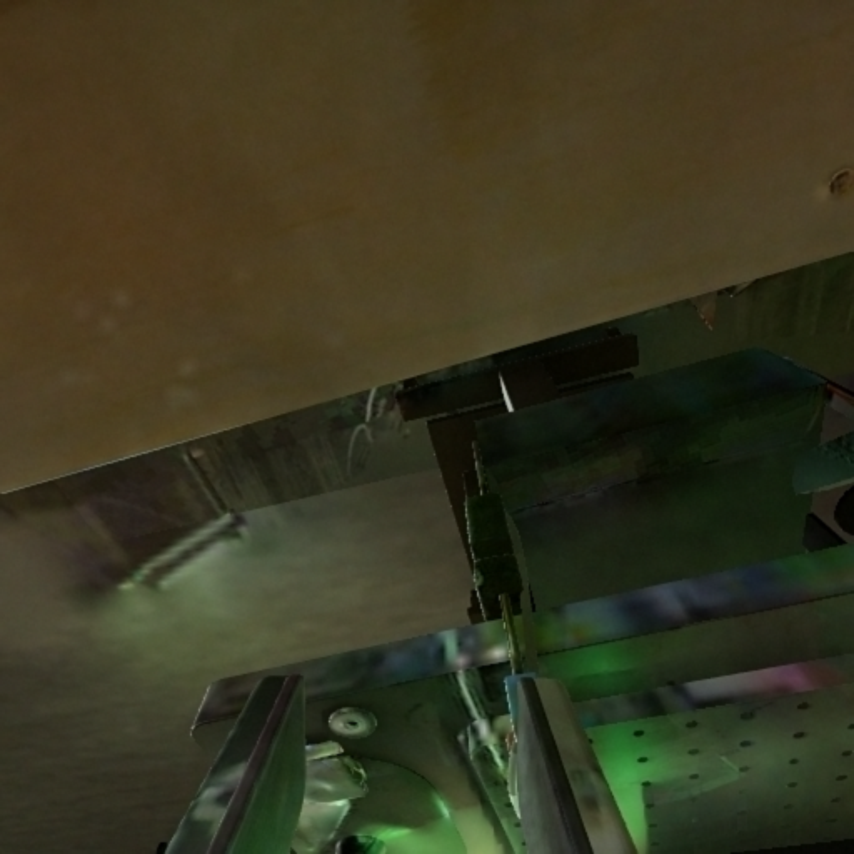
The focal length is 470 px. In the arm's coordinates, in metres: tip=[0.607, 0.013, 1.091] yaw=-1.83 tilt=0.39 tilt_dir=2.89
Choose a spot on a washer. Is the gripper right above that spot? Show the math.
Washer: at (351, 714)
Where the gripper would land: (422, 213)
Gap right in the image ≈ -0.037 m
Gap up in the image ≈ -0.168 m
Image right, in the arm's axes = (cos(yaw), sin(yaw)) = (cos(-1.83), sin(-1.83)) = (-0.256, -0.967)
Image up, in the arm's axes = (-sin(yaw), cos(yaw)) = (0.967, -0.256)
Move = gap right × image right + gap up × image up = -0.037 × (-0.256, -0.967) + (-0.168) × (0.967, -0.256) = (-0.153, 0.079) m
Goal = tip + move = (0.607, 0.013) + (-0.153, 0.079) = (0.454, 0.092) m
Length of the move = √((-0.153)² + 0.079²) = 0.172 m
Lined up (within 0.02 m)? 0.172 ≥ 0.02, so no
